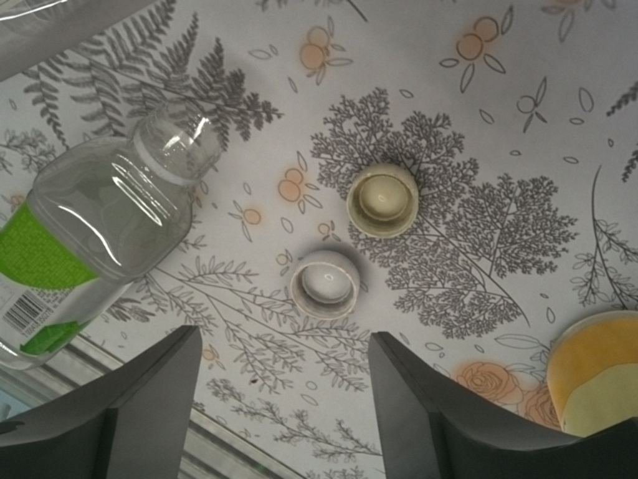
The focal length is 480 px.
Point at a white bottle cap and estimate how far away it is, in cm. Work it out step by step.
Pixel: (326, 282)
Edges: (310, 316), (341, 255)
Apparent span = √((341 − 310)² + (316 − 255)²) = 68 px
True span ≈ 3.5 cm
Distance from the camera = focal length × true span / apparent span = 480 × 3.5 / 68 = 24.7 cm
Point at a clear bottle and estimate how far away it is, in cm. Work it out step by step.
Pixel: (65, 236)
Edges: (41, 169), (137, 278)
Apparent span = √((137 − 41)² + (278 − 169)²) = 145 px
True span ≈ 5.5 cm
Distance from the camera = focal length × true span / apparent span = 480 × 5.5 / 145 = 18.2 cm
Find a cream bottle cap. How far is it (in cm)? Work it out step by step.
Pixel: (367, 201)
Edges: (382, 162), (382, 238)
Apparent span = 238 − 162 = 76 px
True span ≈ 3.3 cm
Distance from the camera = focal length × true span / apparent span = 480 × 3.3 / 76 = 20.8 cm
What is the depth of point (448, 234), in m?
0.219
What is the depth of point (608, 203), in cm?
19.9
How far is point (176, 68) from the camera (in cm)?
21.1
